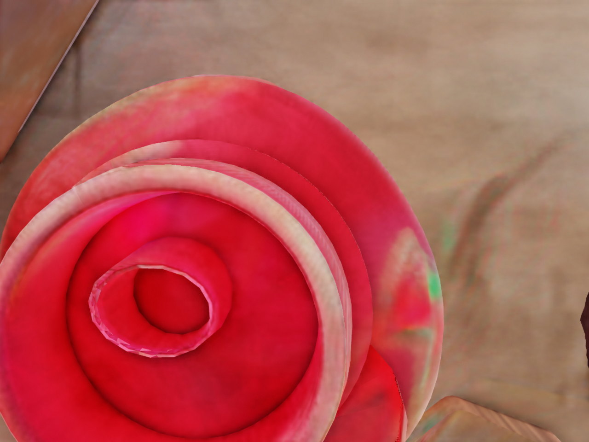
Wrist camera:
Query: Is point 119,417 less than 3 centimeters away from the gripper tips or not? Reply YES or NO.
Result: NO
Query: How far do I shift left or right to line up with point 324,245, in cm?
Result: 1.2 centimeters to the right
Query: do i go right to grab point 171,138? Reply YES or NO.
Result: NO
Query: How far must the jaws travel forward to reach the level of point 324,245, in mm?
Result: 18 millimeters
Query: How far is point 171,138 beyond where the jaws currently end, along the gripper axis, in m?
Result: 0.046 meters
